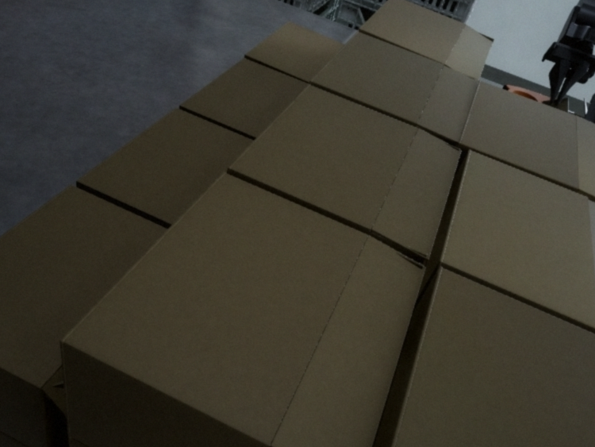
Depth of the point at x=395, y=16 minus depth of the point at x=176, y=140? approximately 16.9 centimetres
Would you say the point at x=143, y=357 or the point at x=319, y=22 is farther from the camera? the point at x=319, y=22
Can you tell how far the point at x=211, y=216 is from the camera? approximately 36.2 centimetres
